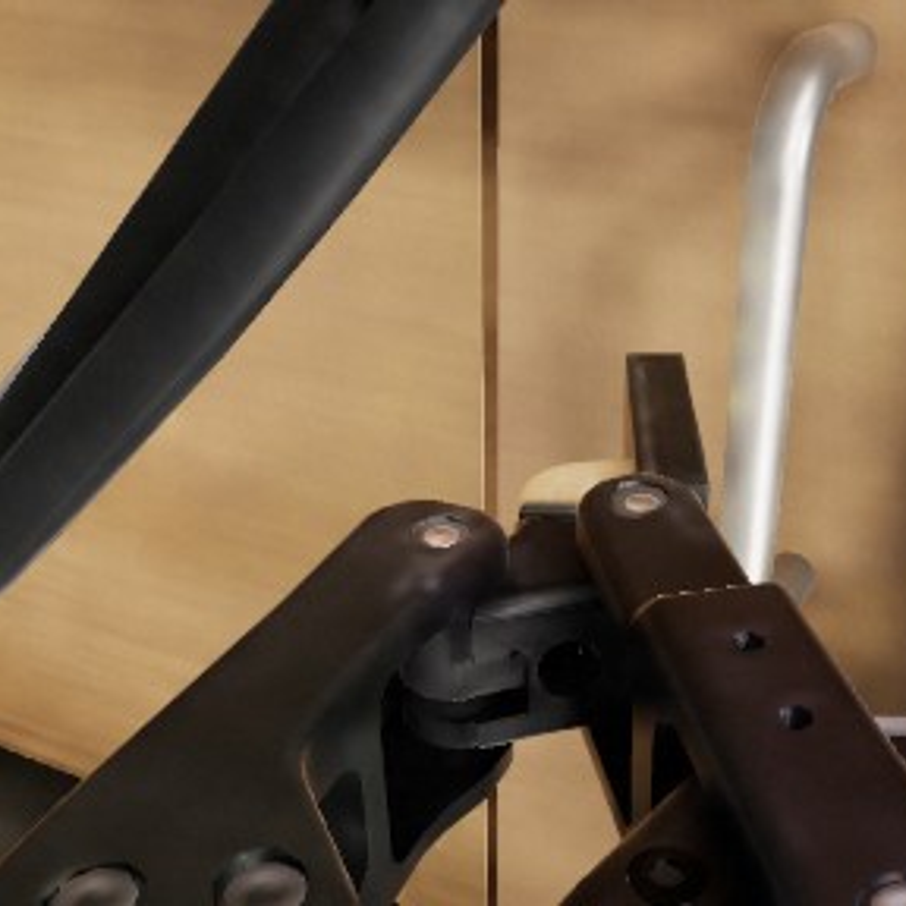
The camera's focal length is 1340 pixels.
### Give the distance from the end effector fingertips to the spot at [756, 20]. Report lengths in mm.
Around 81 mm, I'd say.

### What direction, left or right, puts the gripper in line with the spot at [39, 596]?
Left, as far as I can tell.

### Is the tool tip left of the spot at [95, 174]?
No.

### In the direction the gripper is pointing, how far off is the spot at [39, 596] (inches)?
6.0 in from the fingertips.

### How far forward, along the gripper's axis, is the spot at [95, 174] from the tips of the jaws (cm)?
13.7 cm along the approach axis.

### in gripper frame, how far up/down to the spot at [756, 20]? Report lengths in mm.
Move the gripper 40 mm up.

